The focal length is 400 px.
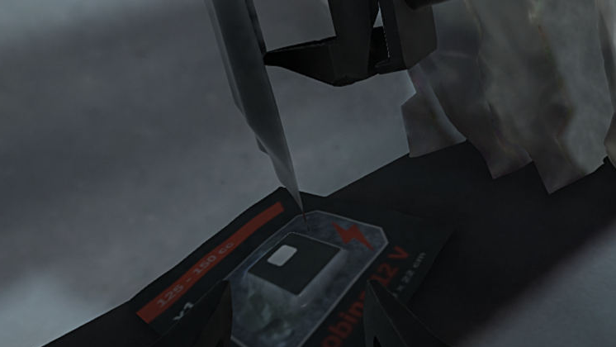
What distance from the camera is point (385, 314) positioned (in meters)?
0.089

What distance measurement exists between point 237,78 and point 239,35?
0.90 inches

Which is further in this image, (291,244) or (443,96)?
(443,96)

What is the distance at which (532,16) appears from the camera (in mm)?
350

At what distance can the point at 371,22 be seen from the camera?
17.2 cm

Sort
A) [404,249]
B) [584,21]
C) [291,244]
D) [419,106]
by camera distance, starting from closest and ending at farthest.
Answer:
1. [404,249]
2. [291,244]
3. [584,21]
4. [419,106]

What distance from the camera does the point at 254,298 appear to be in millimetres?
319

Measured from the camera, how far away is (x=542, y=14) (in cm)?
35.2

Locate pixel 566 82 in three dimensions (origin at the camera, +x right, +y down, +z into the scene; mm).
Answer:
(238, -84, 371)

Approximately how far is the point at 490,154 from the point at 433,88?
8.9 centimetres

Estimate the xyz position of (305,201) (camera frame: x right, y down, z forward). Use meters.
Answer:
(-0.003, 0.030, 0.438)

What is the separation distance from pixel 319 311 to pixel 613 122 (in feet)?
0.881

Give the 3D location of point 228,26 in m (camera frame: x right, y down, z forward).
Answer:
(-0.033, -0.062, 0.168)

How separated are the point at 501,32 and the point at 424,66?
0.071 m

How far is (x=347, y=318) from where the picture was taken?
285mm

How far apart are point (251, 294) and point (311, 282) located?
2.09 inches

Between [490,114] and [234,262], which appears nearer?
[234,262]

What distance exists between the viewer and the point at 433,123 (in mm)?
490

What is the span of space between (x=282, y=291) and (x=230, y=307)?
0.203 meters

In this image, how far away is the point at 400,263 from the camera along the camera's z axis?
1.051ft

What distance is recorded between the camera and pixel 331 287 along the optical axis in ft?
1.018

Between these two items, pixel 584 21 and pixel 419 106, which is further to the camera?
pixel 419 106

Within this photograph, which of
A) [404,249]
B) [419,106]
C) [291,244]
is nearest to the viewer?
[404,249]
